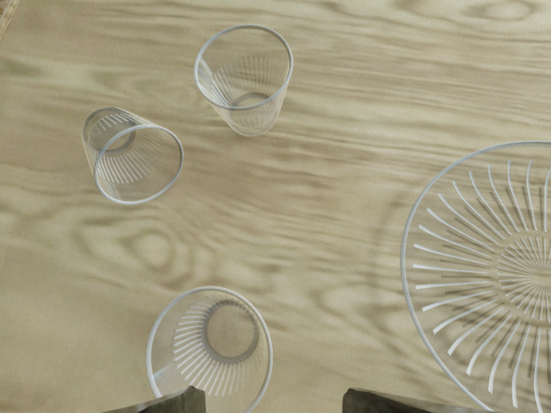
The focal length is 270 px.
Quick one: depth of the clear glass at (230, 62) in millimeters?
272
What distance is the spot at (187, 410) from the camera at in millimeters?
66
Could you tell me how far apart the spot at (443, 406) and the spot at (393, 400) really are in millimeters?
12
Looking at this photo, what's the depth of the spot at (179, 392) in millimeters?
73
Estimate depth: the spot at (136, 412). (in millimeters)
48
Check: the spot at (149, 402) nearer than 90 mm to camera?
Yes.
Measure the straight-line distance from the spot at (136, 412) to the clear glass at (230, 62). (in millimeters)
292
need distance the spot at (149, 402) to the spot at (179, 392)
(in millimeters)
17
